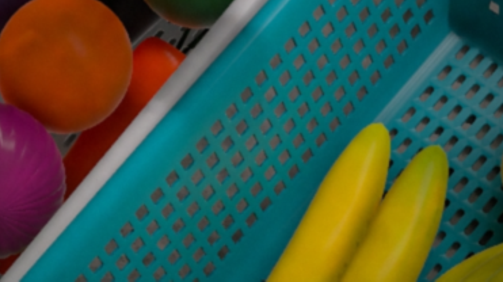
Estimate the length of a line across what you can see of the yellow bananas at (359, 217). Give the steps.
Real span ≈ 6.0 cm
Endpoints: (316, 192), (427, 256)
Span in the image = √((427 − 316)² + (256 − 192)²) = 128 px
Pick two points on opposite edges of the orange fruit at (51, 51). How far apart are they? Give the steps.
Real span ≈ 6.7 cm
Endpoints: (8, 21), (121, 100)
Span in the image = √((121 − 8)² + (100 − 21)²) = 138 px
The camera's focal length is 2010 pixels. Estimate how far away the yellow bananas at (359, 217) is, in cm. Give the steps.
Distance = focal length × real span ÷ span in the image = 2010 × 6.0 ÷ 128 = 94.2 cm
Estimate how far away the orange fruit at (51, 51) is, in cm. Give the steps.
Distance = focal length × real span ÷ span in the image = 2010 × 6.7 ÷ 138 = 97.6 cm
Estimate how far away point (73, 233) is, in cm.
88.5
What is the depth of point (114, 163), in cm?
89.7
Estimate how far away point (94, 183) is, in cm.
89.5
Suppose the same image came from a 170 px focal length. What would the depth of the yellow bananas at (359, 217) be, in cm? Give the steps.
Distance = focal length × real span ÷ span in the image = 170 × 6.0 ÷ 128 = 8.0 cm
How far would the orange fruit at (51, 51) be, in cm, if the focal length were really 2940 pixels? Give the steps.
Distance = focal length × real span ÷ span in the image = 2940 × 6.7 ÷ 138 = 142.7 cm
